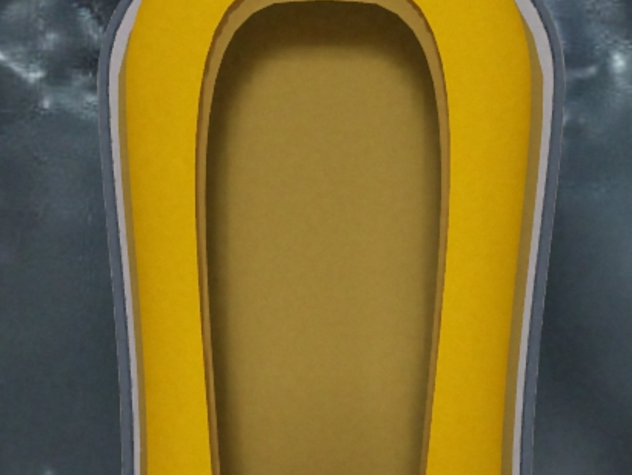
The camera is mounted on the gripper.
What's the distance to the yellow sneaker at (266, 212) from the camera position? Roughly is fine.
Close to 17 cm.
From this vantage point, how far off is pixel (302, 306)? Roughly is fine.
Its depth is about 17 cm.
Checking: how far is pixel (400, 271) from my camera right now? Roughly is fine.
The camera is 17 cm from pixel (400, 271).
